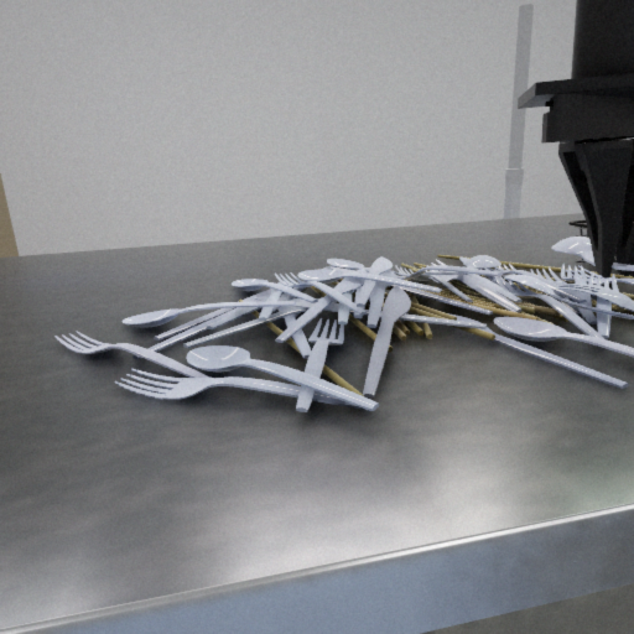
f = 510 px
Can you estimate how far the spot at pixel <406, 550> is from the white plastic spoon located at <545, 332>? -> Approx. 9.5 in.
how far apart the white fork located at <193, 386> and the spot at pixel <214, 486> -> Approx. 3.9 in.
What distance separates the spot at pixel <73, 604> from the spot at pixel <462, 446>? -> Approx. 6.6 in.
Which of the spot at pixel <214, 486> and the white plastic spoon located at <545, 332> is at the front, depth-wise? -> The spot at pixel <214, 486>.
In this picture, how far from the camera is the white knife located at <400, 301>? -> Approx. 16.1 in.
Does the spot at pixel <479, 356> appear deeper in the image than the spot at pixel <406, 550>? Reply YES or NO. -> YES.
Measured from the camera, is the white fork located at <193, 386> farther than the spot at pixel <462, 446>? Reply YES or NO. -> YES.
